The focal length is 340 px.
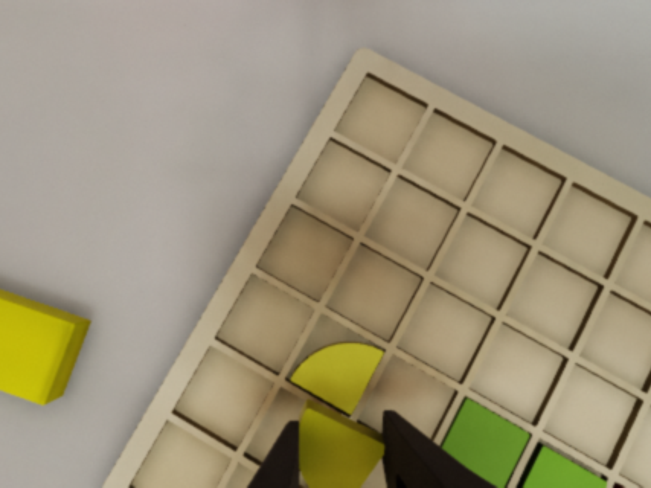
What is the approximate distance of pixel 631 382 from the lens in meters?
0.129

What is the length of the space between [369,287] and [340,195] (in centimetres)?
3.6

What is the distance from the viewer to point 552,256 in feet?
0.424

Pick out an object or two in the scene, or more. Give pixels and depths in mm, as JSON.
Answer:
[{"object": "yellow block", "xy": [20, 357], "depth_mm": 112}, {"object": "yellow quarter round tile", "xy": [346, 385], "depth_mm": 120}]

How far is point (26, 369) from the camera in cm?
11.2

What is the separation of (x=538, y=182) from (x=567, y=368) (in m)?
0.069

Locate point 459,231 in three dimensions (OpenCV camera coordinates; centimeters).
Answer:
(5.0, -0.5, 13.1)

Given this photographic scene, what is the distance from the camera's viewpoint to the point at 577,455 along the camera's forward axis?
0.405ft

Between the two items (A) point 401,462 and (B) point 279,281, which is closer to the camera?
(A) point 401,462

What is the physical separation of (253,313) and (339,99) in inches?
3.44

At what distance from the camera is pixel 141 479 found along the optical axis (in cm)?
11.7

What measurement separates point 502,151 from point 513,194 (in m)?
0.017

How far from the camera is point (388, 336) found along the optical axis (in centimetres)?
12.6

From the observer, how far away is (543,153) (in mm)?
132

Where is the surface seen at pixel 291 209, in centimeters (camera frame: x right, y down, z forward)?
(-1.3, -1.3, 12.8)

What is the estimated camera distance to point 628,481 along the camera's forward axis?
0.124m

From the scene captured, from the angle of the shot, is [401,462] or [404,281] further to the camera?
[404,281]

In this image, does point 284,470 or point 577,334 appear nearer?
point 284,470
